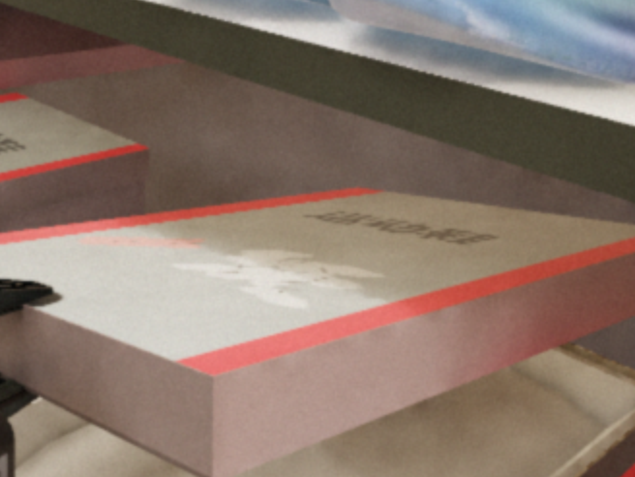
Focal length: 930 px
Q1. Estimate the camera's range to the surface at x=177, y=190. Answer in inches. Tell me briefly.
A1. I'd say 51.3 inches.

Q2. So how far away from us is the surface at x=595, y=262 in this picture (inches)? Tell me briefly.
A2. Roughly 16.3 inches from the viewpoint.

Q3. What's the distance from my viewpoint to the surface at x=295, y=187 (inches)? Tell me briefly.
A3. I'd estimate 45.1 inches.

